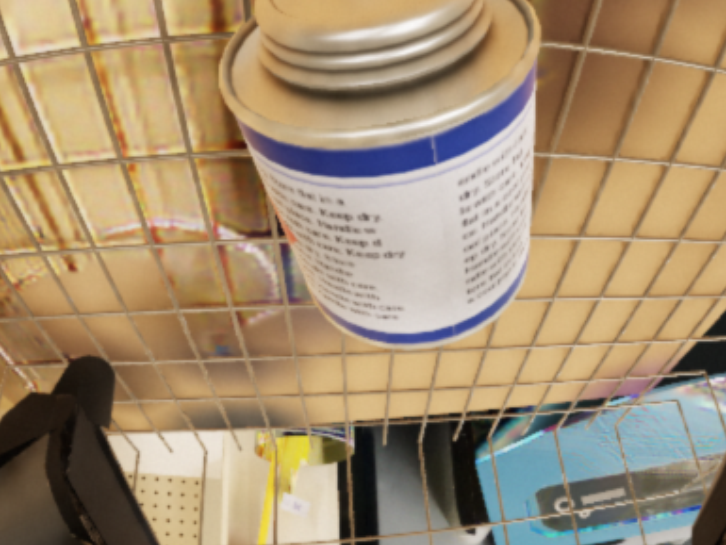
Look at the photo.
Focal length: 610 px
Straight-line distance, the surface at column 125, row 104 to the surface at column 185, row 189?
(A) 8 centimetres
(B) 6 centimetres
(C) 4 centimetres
C
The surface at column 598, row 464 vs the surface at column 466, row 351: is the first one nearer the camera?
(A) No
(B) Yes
A
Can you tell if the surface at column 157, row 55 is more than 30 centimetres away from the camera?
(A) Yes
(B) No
B
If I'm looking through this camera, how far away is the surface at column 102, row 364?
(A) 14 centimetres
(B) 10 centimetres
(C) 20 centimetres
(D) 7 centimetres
B
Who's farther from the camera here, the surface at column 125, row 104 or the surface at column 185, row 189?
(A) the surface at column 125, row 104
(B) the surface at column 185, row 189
B
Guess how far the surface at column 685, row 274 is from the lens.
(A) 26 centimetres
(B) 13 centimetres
A
